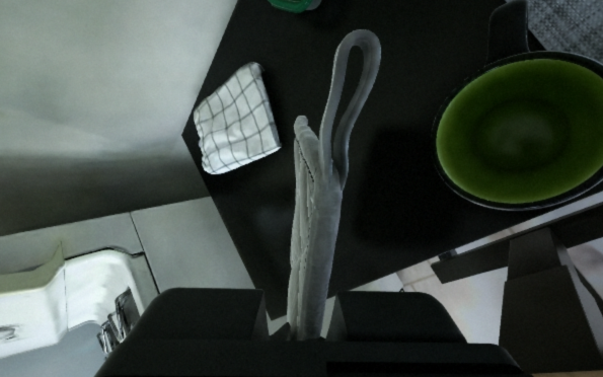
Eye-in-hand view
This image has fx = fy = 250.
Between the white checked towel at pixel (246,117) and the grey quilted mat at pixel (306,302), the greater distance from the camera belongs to the white checked towel.
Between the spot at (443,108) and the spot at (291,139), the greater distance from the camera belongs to the spot at (291,139).
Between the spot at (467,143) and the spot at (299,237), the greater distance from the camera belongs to the spot at (467,143).
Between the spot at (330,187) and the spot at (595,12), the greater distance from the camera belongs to the spot at (595,12).
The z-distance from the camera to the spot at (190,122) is 24.0 inches.
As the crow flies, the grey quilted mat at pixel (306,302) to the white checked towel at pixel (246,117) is 16.0 inches.
